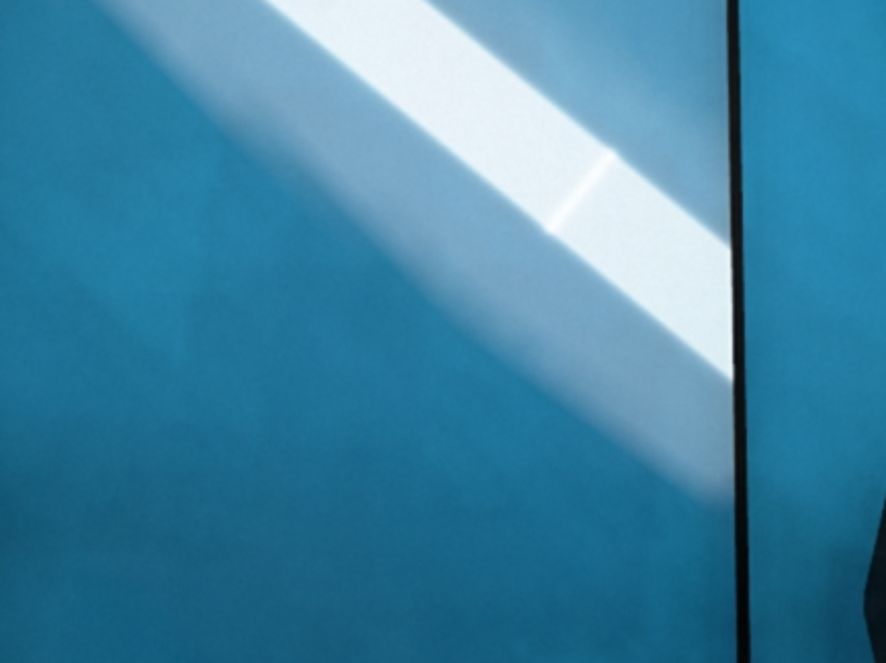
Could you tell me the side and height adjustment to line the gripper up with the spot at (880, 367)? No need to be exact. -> right by 5 cm; up by 0 cm
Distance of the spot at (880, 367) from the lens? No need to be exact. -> 13 cm
